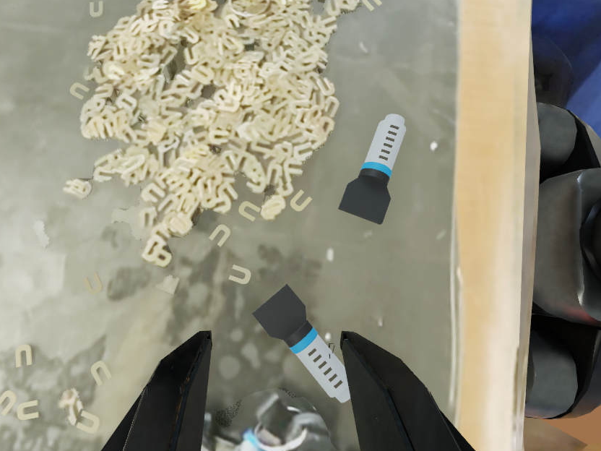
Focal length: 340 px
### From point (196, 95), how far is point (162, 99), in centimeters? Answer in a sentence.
The estimated distance from point (162, 99) to point (196, 95) is 2.0 cm.

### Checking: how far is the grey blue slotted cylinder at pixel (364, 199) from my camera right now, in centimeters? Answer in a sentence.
The estimated depth of the grey blue slotted cylinder at pixel (364, 199) from the camera is 18.3 cm.

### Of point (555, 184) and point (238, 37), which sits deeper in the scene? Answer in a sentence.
As for point (555, 184) and point (238, 37), the farther away is point (555, 184).

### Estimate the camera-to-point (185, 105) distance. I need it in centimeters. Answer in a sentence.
Point (185, 105) has a depth from the camera of 18.4 cm.

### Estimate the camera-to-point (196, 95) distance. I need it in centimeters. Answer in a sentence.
Looking through the camera, point (196, 95) is about 18.4 cm away.

